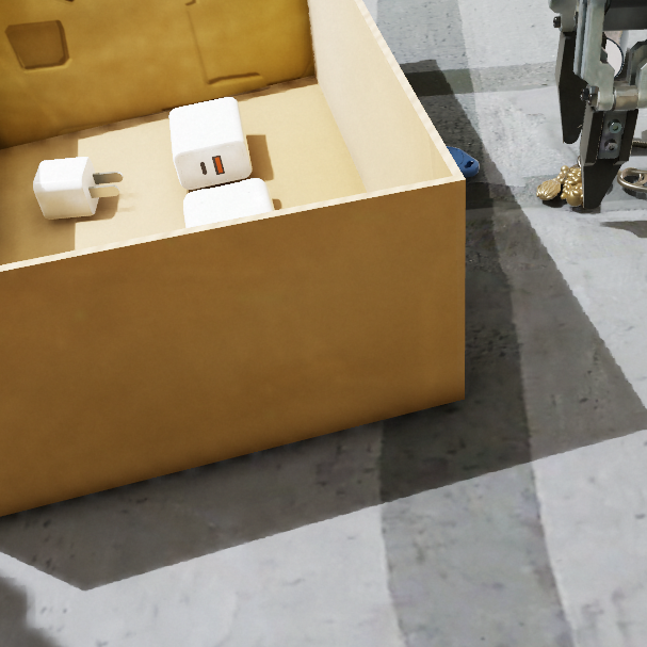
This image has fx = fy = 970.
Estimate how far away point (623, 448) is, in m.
0.38
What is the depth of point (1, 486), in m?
0.38
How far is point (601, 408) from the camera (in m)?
0.40
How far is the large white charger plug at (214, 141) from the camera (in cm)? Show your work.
Actual span: about 4.0 cm
Edges: (172, 151), (246, 135)
Span in pixels = sqrt((246 - 172)^2 + (151 - 135)^2) = 76 px
Depth = focal length * actual span / span in pixels = 970 * 4.0 / 76 = 51.1 cm
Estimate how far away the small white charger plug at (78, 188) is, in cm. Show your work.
Actual span: about 3.1 cm
Edges: (75, 157), (81, 216)
Span in pixels = sqrt((81 - 75)^2 + (216 - 157)^2) = 59 px
Depth = focal length * actual span / span in pixels = 970 * 3.1 / 59 = 51.0 cm
